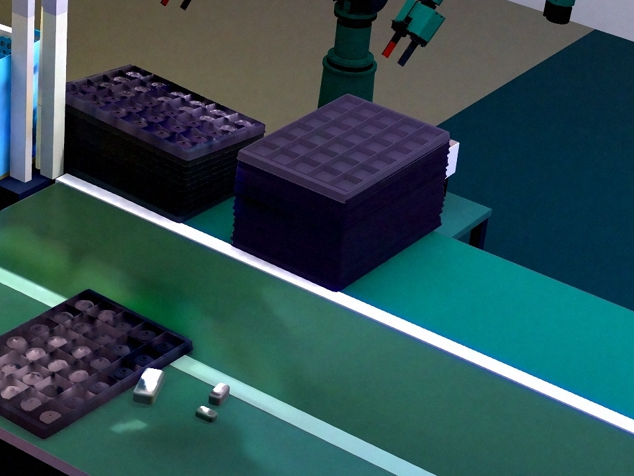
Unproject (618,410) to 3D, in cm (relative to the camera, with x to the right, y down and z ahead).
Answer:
(61.4, 35.2, 367.6)

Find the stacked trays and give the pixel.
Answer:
(144, 190)

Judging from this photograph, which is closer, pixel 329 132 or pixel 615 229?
pixel 329 132

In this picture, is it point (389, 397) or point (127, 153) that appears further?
point (127, 153)

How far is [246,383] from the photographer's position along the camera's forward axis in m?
3.643

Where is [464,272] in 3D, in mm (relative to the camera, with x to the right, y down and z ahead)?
(336, 77, 4108)

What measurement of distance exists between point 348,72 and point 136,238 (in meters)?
1.271

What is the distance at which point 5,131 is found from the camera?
4.239 meters

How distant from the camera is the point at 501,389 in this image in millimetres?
3710

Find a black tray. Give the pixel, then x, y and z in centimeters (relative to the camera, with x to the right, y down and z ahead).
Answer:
(74, 340), at (-49.3, 20.8, 367.4)

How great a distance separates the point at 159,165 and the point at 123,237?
0.187 metres

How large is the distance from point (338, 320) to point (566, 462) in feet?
2.074

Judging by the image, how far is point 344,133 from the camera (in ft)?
13.626

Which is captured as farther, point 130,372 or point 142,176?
point 142,176

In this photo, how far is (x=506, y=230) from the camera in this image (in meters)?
5.876

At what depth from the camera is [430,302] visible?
3978 mm

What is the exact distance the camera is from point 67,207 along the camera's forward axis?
165.53 inches

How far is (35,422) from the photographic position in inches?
134.52

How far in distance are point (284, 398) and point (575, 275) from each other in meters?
2.240
